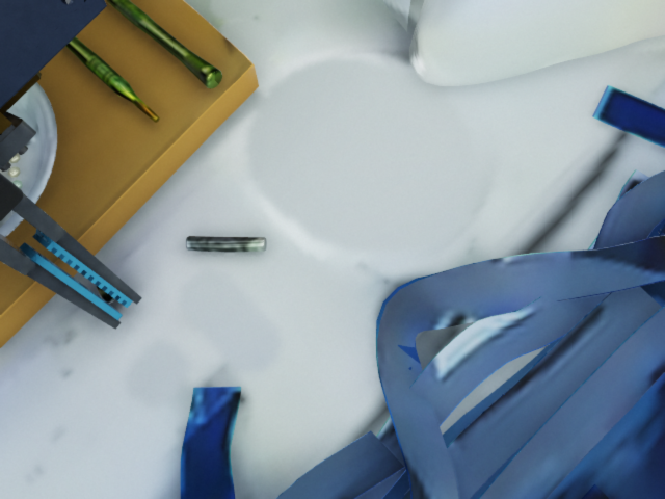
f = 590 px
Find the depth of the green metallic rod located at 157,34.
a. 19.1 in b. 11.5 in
b
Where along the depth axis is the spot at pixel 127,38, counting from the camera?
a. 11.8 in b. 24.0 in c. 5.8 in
a
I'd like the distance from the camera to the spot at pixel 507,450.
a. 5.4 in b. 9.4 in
b
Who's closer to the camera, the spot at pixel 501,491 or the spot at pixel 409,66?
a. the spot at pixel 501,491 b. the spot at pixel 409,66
a
